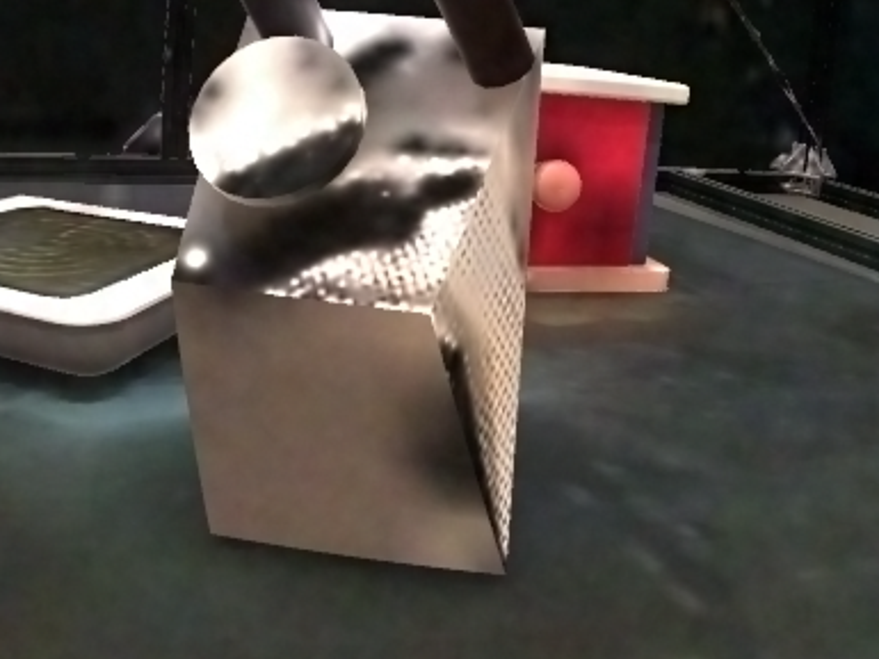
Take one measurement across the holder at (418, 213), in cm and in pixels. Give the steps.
True size ≈ 13.0 cm
Edges: (329, 553), (368, 14)
Apparent size = √((368 - 329)² + (553 - 14)²) = 540 px
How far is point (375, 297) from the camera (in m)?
0.179
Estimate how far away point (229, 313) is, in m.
0.181
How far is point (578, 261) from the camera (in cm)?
47.6
